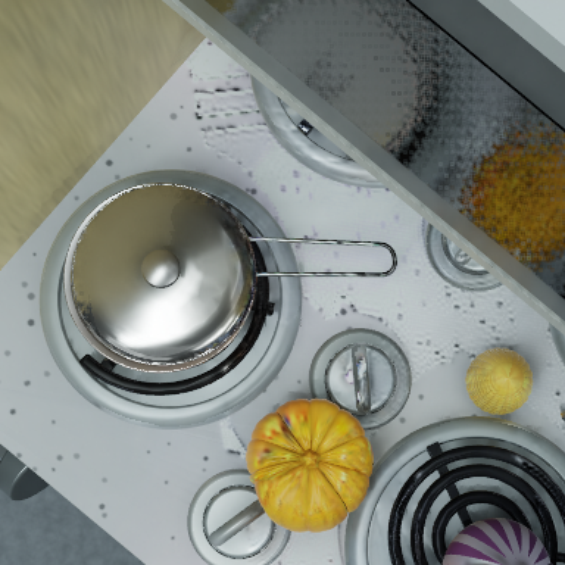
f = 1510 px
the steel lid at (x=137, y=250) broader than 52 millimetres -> Yes
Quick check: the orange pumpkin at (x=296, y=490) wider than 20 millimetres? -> Yes
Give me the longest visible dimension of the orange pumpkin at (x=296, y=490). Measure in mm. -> Approx. 62 millimetres
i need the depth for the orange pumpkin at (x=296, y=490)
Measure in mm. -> Approx. 732 millimetres
